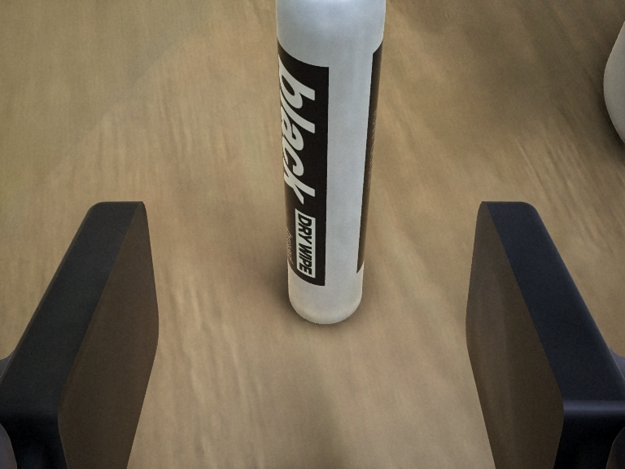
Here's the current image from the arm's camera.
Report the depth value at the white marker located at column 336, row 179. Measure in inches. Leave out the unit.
5.0
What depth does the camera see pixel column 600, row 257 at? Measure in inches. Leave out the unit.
7.2
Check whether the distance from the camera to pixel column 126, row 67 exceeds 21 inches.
no
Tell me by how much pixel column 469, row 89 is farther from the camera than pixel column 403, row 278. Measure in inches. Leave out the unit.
1.5
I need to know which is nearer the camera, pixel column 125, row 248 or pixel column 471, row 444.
pixel column 125, row 248
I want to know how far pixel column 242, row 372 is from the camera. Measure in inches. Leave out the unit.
6.6
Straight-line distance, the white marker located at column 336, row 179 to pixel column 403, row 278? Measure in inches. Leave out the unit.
2.4
